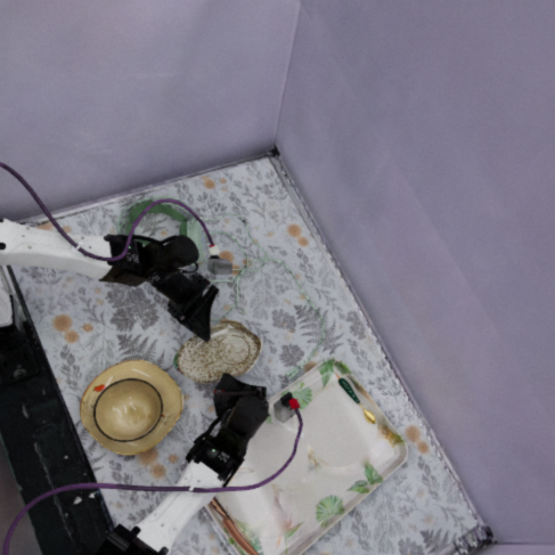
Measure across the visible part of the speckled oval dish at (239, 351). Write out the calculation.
Real size: about 17.4 cm
Edge pixels: (182, 374), (256, 335)
Size in pixels = sqrt((256 - 182)^2 + (374 - 335)^2) = 84 px
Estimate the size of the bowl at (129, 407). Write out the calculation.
Real size: about 12.8 cm
Edge pixels: (106, 388), (150, 432)
Size in pixels = sqrt((150 - 106)^2 + (432 - 388)^2) = 62 px
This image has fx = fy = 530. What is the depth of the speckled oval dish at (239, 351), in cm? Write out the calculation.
Distance from the camera = focal length * real size / size in pixels = 530 * 17.4 / 84 = 109.8 cm
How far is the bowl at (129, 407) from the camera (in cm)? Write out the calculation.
Distance from the camera = focal length * real size / size in pixels = 530 * 12.8 / 62 = 109.4 cm
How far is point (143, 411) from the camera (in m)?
1.130
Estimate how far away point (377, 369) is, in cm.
132.2
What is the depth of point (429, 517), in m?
1.214
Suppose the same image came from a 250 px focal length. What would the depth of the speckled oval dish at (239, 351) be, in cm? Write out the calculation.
Distance from the camera = focal length * real size / size in pixels = 250 * 17.4 / 84 = 51.8 cm
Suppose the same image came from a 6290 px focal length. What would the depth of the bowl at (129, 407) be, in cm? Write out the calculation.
Distance from the camera = focal length * real size / size in pixels = 6290 * 12.8 / 62 = 1298.6 cm
